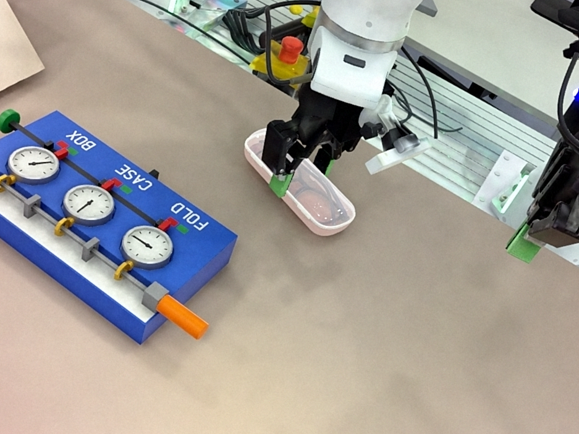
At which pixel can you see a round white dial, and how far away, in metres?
(99, 202), 0.668 metres

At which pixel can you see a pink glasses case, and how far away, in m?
(327, 217), 0.768 m

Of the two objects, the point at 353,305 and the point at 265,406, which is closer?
the point at 265,406

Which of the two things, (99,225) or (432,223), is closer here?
(99,225)

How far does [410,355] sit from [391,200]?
231 mm

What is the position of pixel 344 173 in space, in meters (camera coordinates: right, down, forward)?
(0.070, -0.055, 0.888)

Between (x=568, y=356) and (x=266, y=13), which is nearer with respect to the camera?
(x=266, y=13)

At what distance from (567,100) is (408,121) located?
1.576 feet

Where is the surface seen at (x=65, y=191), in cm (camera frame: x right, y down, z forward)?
(-21.5, -2.5, 67.1)

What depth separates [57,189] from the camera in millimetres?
669

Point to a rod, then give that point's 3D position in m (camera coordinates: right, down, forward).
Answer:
(183, 318), at (-0.091, 0.088, 0.603)

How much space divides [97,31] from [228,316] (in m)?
0.48

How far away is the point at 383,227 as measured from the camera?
2.749 ft

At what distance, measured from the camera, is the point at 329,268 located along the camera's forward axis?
2.508 feet

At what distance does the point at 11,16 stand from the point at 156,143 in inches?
8.77

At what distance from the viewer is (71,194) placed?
2.176ft

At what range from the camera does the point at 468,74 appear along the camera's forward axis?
1.52 m

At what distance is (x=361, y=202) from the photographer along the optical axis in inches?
33.81

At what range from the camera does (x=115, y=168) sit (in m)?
0.71

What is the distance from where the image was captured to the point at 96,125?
81.5cm
